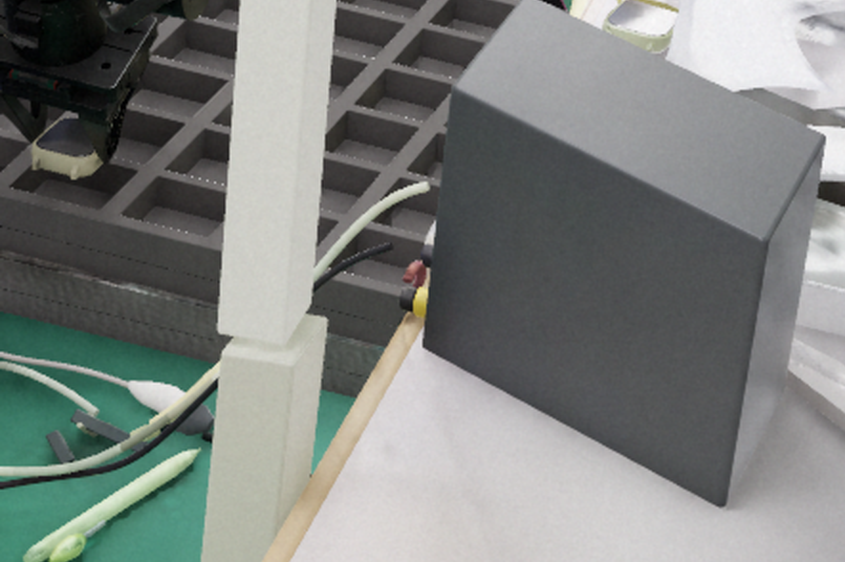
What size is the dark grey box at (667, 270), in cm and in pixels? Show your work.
True size ≈ 19.0 cm
Edges: (441, 164), (795, 331)
Apparent size = √((795 - 441)² + (331 - 164)²) = 391 px
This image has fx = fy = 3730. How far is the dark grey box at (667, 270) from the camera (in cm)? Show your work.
Depth = focal length · true size / apparent size = 3730 · 19.0 / 391 = 181.3 cm
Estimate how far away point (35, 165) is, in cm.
227.7
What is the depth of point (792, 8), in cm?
219.4
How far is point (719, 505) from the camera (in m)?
1.78
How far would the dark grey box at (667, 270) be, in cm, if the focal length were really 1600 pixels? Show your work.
Depth = focal length · true size / apparent size = 1600 · 19.0 / 391 = 77.7 cm
